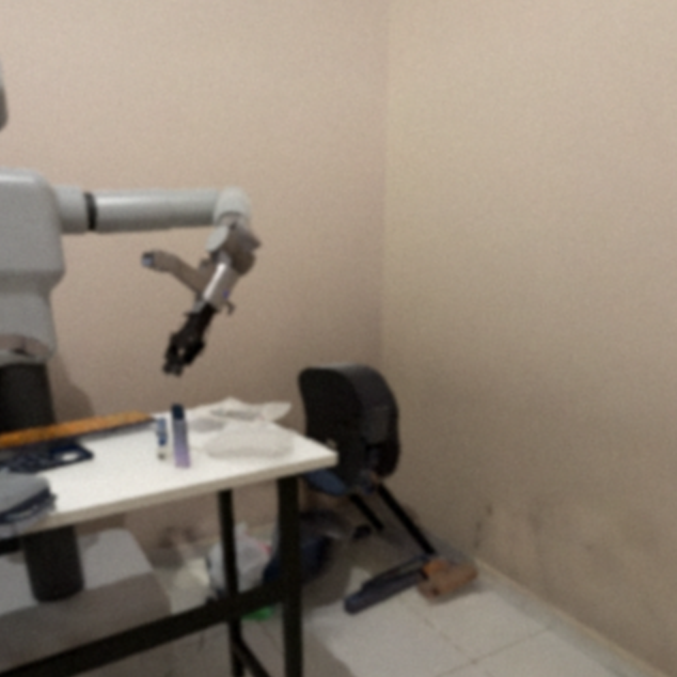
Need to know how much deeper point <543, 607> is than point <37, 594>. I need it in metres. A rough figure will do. 0.3 metres
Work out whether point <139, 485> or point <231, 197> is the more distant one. Point <231, 197>
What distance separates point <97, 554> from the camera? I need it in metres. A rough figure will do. 1.4 metres
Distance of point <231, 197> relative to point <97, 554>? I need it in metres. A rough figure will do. 1.0 metres
